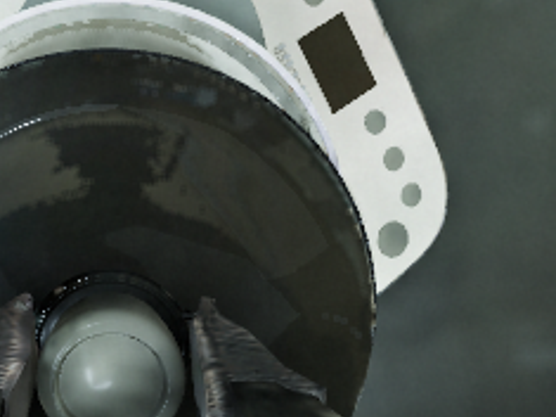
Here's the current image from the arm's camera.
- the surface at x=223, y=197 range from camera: 12.6 centimetres.
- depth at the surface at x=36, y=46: 18.3 centimetres.
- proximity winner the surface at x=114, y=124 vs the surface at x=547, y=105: The surface at x=114, y=124.
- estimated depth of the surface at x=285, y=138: 13.3 centimetres.
